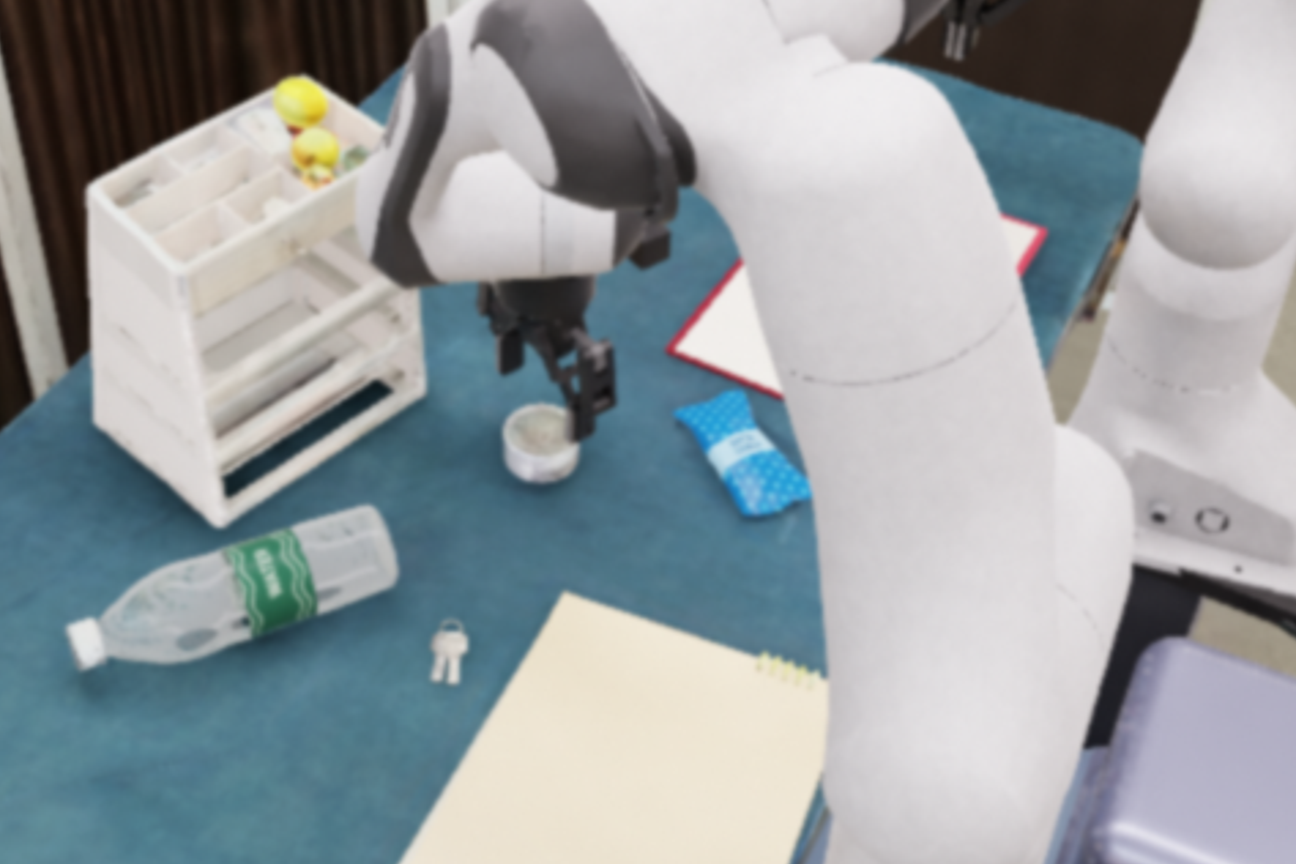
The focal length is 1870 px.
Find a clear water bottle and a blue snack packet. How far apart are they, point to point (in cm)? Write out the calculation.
Clear water bottle: pixel (359, 564), depth ≈ 130.0 cm
Blue snack packet: pixel (742, 455), depth ≈ 143.3 cm
Offset across the image ≈ 28.6 cm
Depth offset = 143.3 − 130.0 = 13.3 cm
Total distance = √(offset across the image² + depth offset²) = √(28.6² + 13.3²) = 31.5 cm
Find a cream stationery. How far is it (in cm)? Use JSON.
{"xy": [630, 734], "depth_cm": 124.9}
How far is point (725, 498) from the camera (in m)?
1.422
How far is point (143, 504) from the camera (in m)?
1.407
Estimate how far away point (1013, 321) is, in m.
0.764
